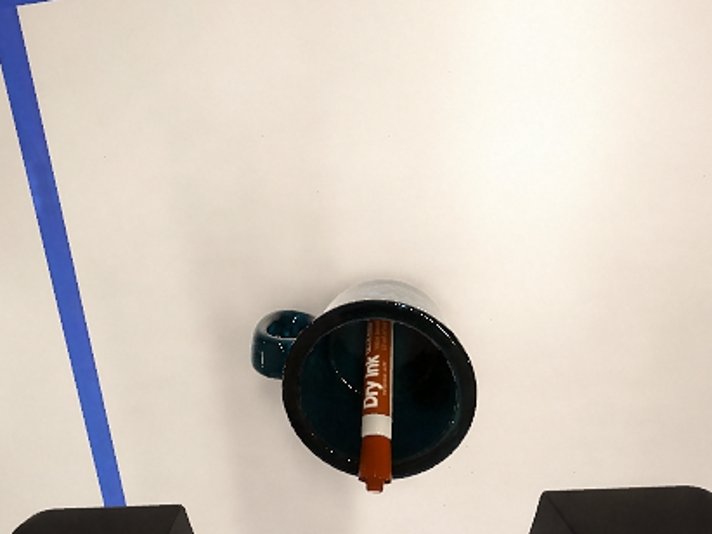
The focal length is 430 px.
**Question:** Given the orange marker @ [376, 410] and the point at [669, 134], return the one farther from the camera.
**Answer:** As for the orange marker @ [376, 410] and the point at [669, 134], the farther away is the point at [669, 134].

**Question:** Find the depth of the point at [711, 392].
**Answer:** From the viewpoint of this photo, the point at [711, 392] is 30.0cm away.

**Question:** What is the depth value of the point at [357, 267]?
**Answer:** The distance from the camera to the point at [357, 267] is 31.1cm.

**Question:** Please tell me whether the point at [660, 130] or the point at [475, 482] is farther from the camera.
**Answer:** Comparing how far the point at [660, 130] and the point at [475, 482] are from the camera, the farther is the point at [475, 482].

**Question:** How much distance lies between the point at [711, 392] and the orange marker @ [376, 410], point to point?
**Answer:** The real-world distance between the point at [711, 392] and the orange marker @ [376, 410] is approximately 23.2cm.

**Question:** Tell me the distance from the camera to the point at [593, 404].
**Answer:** The point at [593, 404] lies at roughly 30.9cm from the camera.

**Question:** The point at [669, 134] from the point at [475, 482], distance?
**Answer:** The vector from the point at [669, 134] to the point at [475, 482] has a length of 26.2cm.

